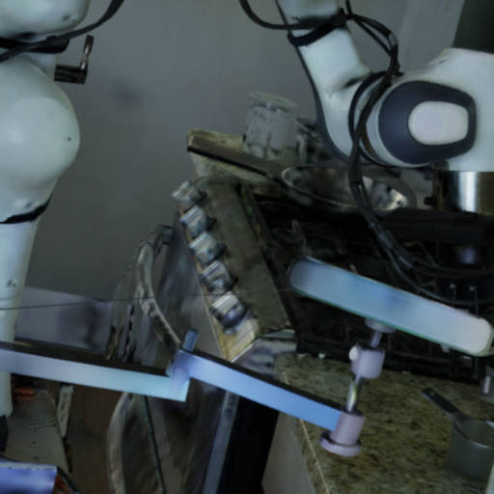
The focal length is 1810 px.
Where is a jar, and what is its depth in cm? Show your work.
Position in the image: (260, 116)
Opposite edges: (259, 157), (274, 94)
Apparent span = √((274 − 259)² + (157 − 94)²) = 65 px
Physical span ≈ 12.3 cm
Distance = focal length × physical span ÷ apparent span = 1810 × 12.3 ÷ 65 = 342.5 cm
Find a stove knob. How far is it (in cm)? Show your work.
Position in the image: (203, 250)
Opposite edges: (194, 256), (215, 239)
Apparent span = √((215 − 194)² + (256 − 239)²) = 27 px
Physical span ≈ 4.0 cm
Distance = focal length × physical span ÷ apparent span = 1810 × 4.0 ÷ 27 = 268.1 cm
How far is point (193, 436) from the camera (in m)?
2.537
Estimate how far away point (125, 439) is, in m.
3.147
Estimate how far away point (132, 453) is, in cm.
304.4
